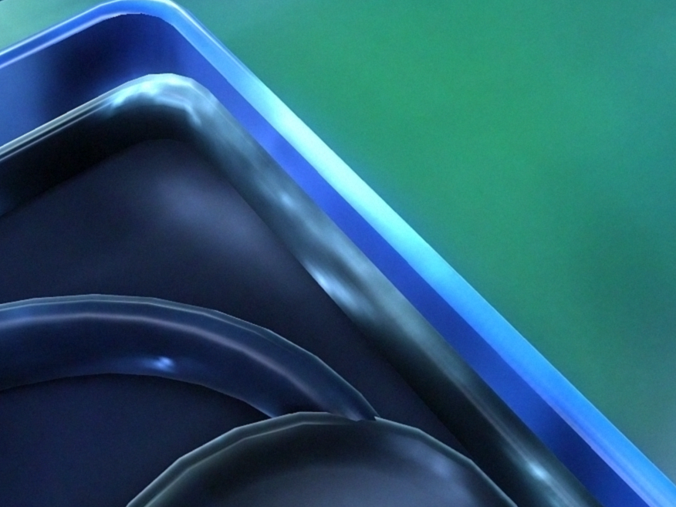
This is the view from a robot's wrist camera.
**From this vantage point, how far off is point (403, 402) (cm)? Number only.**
15

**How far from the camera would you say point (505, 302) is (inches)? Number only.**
11

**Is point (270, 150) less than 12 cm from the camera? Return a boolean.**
False

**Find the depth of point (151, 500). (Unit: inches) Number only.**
4

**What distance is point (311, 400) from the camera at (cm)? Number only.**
12

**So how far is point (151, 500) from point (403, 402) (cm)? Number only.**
6

